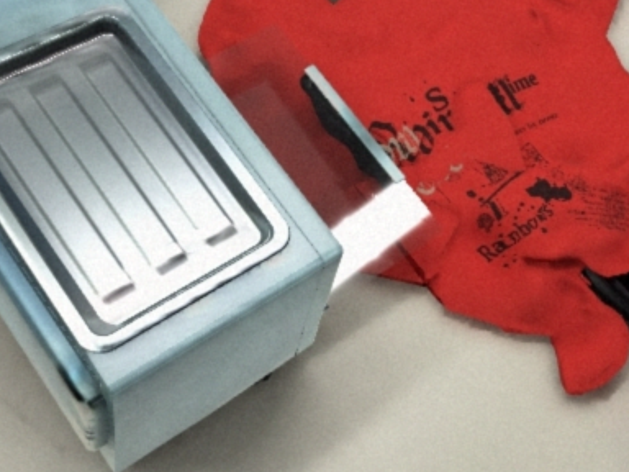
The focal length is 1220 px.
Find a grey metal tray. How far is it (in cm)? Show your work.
Position in the image: (118, 194)
Edges: (5, 231), (198, 105)
Apparent span = √((198 − 5)² + (231 − 105)²) = 230 px
Actual span ≈ 15.3 cm
Distance from the camera = focal length × actual span ÷ apparent span = 1220 × 15.3 ÷ 230 = 81.2 cm
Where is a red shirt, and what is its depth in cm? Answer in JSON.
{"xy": [472, 28], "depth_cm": 118.7}
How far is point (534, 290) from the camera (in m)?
1.02
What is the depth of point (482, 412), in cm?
98.9
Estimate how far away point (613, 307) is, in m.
1.03
